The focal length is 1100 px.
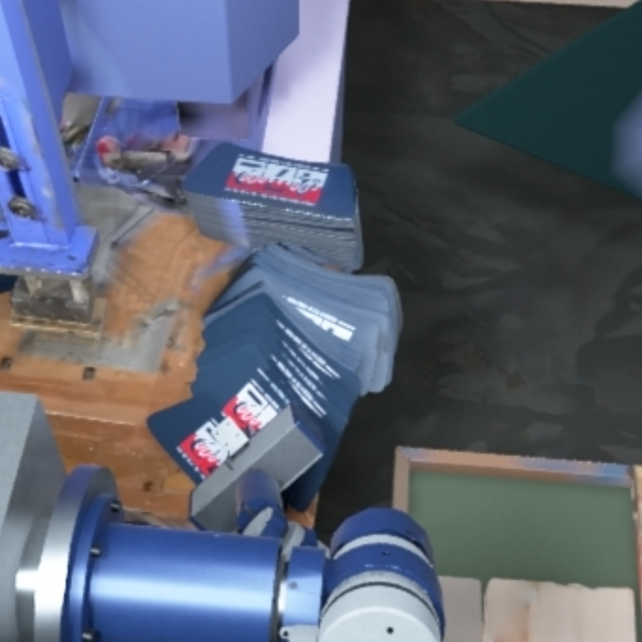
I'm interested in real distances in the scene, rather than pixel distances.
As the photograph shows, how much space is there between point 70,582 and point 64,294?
70.3 centimetres

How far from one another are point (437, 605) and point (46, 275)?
27.87 inches

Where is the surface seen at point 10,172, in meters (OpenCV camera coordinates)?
(-0.320, -0.153, 1.133)

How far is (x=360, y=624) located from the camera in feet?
2.04

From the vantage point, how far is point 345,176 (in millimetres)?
1406

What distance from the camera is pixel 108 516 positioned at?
0.69m

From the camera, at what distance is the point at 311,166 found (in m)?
1.42

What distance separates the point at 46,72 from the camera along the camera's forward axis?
3.816ft

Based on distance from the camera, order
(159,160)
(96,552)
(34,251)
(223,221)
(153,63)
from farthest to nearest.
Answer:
1. (159,160)
2. (223,221)
3. (153,63)
4. (34,251)
5. (96,552)

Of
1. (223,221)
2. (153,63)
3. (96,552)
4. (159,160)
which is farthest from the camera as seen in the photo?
(159,160)

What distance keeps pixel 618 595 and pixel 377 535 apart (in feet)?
2.93

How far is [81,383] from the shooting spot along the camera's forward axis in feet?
4.41

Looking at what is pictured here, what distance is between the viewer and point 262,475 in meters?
1.07

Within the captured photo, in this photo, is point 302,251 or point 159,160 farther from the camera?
point 159,160

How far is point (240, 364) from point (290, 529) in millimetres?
389

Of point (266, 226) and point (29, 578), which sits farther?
point (266, 226)

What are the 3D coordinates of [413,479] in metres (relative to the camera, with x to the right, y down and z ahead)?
(0.139, 0.239, 1.647)

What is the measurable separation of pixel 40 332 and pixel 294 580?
0.82 metres

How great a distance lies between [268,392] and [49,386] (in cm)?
27.3

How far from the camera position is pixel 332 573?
682mm

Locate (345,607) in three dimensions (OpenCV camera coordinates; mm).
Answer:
(14, 167, 631)

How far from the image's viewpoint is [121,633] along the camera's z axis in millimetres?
662
